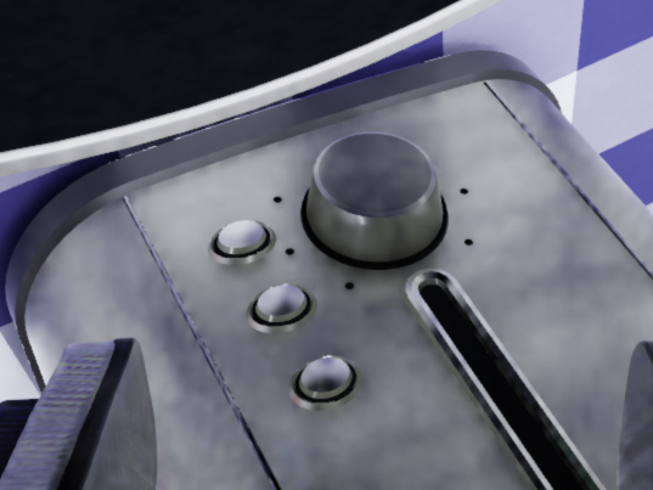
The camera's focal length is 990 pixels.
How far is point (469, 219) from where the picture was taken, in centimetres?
21.0 centimetres
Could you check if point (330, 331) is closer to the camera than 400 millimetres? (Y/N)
Y
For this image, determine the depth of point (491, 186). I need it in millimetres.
217 millimetres
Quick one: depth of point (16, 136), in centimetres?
8.4 centimetres
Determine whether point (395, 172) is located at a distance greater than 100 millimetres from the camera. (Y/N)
Y
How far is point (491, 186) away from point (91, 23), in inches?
5.3 inches
